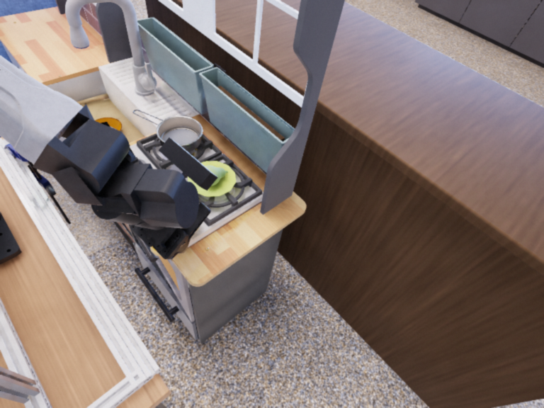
* **point (x=77, y=331) depth value:** 19.8 inches
* **camera-to-tap spout near (x=82, y=43) distance:** 28.1 inches
* **measured depth of the tap lever near (x=149, y=82):** 32.0 inches
* **depth of the grey oven panel near (x=144, y=260):** 38.7 inches
* **point (x=81, y=343) vs point (x=312, y=312) farther:** Point (x=312, y=312)
* **point (x=10, y=217) camera distance:** 23.9 inches
